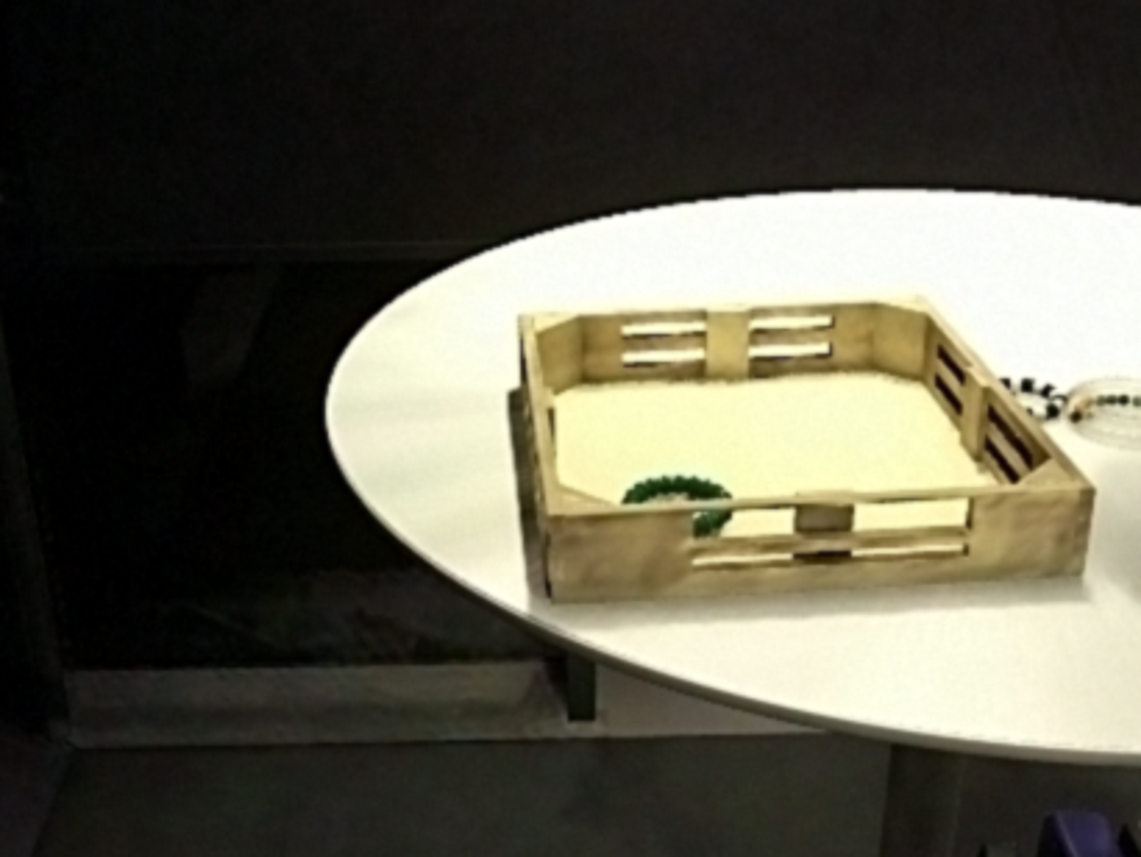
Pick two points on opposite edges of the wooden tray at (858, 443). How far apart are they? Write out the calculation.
Real size ~ 28.7 cm
Edges: (529, 459), (1043, 431)
Size in the image = sqrt((1043 - 529)**2 + (459 - 431)**2) = 515 px
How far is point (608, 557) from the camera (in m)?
0.758
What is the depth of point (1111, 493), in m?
0.872
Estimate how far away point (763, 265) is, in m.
1.269
